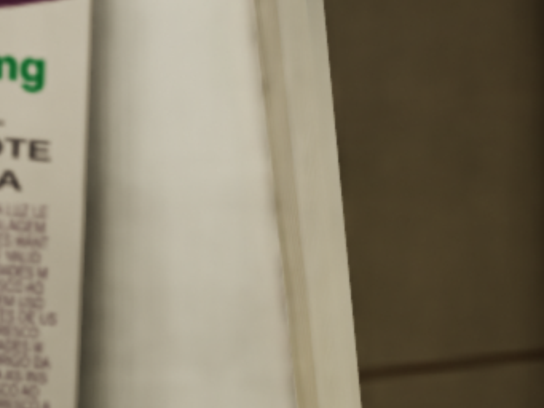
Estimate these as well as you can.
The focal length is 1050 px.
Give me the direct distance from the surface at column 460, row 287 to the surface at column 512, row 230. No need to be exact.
2 cm.

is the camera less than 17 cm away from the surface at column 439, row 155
No.

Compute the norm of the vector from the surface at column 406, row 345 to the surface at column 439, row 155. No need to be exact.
5 cm.

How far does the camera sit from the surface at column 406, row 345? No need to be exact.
27 cm.

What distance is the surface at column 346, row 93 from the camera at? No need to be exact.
26 cm.

